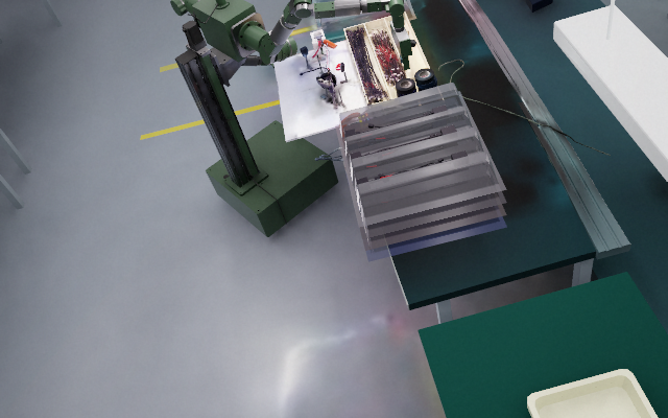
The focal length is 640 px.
Find the distance between the spot at column 402, row 255 and the translucent ridged tray at column 365, row 196. Measure in centimeters. A rough figure will do. Spell it out.
twenty-seven centimetres
What distance is the translucent ridged tray at column 365, row 196 from the camera at, in centimeters? A rough figure will do. Spell it out.
two hundred three centimetres
Tell me how far into the scene the spot at column 222, row 96 sits, measured from the camera. Measure in centimeters. A rough figure will do. Spell it out.
two hundred ninety-six centimetres
Which is the closer of the two, the spot at column 258, row 26 or the spot at column 664, row 271?
the spot at column 664, row 271
What depth does the camera see the spot at column 612, row 331 at, in centimeters? A rough figure will do. Spell it out.
one hundred eighty-three centimetres
What distance separates the spot at column 258, row 26 from the spot at column 612, row 331, in centimeters? A rough figure will do. Spell it out.
one hundred eighty-five centimetres
Which is the far one, the spot at column 265, row 280 or the spot at column 478, row 268?
the spot at column 265, row 280
